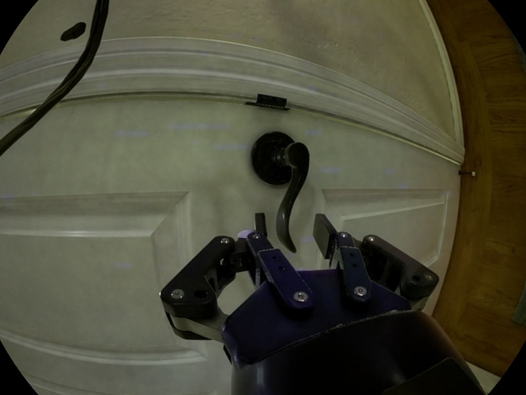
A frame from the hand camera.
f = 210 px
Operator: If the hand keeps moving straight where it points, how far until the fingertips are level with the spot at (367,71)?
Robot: 189 millimeters
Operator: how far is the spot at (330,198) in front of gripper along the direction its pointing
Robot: 122 millimeters
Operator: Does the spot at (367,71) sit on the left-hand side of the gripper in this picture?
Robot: no
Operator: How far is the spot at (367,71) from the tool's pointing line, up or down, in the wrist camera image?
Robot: 203 millimeters up
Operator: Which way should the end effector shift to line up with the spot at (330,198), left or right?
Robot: right
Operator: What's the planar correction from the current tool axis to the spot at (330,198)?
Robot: 83 millimeters right, 19 millimeters down
